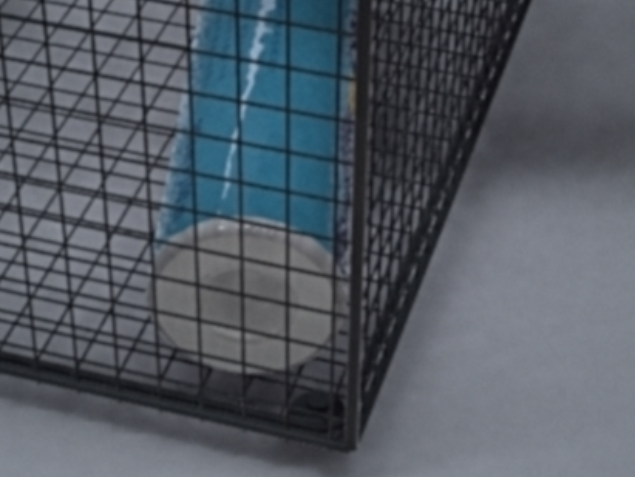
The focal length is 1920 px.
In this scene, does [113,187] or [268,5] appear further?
[113,187]

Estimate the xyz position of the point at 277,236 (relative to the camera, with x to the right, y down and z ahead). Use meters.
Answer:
(-0.011, 0.000, 0.534)

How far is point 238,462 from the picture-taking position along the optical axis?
564 mm

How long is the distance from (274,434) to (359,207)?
9.2 centimetres

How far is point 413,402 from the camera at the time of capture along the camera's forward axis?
585mm

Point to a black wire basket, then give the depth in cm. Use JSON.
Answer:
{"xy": [315, 426], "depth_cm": 55.3}

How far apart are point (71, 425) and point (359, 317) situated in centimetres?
10.9

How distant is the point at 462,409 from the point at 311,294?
6.8 cm

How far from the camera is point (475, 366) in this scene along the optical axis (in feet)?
1.961

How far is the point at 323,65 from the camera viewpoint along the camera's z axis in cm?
60.2

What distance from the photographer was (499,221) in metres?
0.653

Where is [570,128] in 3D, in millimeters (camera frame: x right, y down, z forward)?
(92, -40, 696)

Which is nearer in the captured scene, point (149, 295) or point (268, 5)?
point (149, 295)

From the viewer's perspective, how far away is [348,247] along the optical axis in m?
0.564

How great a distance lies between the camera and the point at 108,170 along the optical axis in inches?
25.31

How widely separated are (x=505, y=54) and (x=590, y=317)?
123 millimetres

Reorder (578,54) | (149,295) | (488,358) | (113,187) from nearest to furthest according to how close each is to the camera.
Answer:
1. (149,295)
2. (488,358)
3. (113,187)
4. (578,54)

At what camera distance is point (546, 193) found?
0.666 meters
